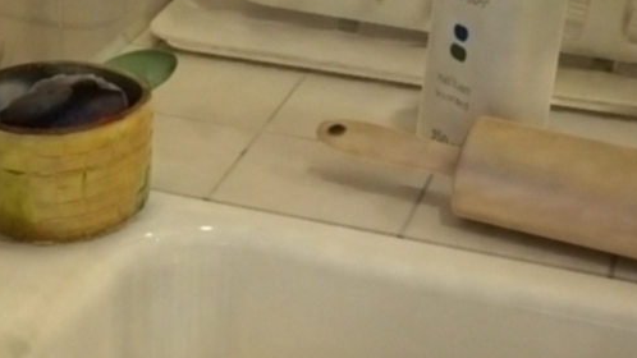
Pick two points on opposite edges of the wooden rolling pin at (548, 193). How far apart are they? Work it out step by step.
Real size ≈ 5.6 cm
Edge pixels: (539, 235), (563, 132)
Size in the image = √((563 - 539)² + (235 - 132)²) = 106 px
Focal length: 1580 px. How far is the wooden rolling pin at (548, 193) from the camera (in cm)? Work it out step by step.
Distance = focal length · real size / size in the image = 1580 · 5.6 / 106 = 83.5 cm
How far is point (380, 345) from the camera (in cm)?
84.7
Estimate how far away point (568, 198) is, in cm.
82.1
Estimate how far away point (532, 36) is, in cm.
86.3
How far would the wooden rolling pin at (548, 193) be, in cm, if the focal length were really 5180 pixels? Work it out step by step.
Distance = focal length · real size / size in the image = 5180 · 5.6 / 106 = 273.7 cm
